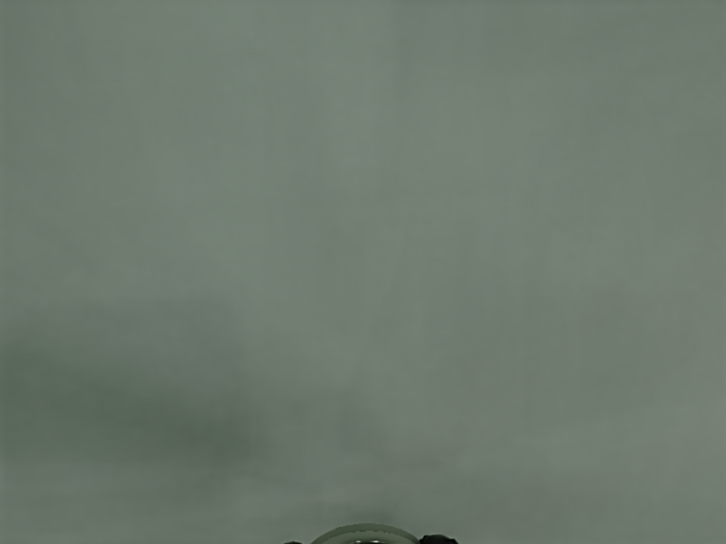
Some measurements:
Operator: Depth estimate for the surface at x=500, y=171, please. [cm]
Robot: 8.6 cm from the camera.
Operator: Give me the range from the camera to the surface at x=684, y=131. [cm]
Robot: Close to 8.4 cm.
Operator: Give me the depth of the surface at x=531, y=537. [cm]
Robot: Close to 12.5 cm.
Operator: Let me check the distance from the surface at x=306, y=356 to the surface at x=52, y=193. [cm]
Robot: Somewhere around 4.2 cm.
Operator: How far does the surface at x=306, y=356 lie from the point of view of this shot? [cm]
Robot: Looks like 10.1 cm.
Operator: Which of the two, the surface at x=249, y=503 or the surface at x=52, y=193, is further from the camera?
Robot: I think the surface at x=249, y=503.
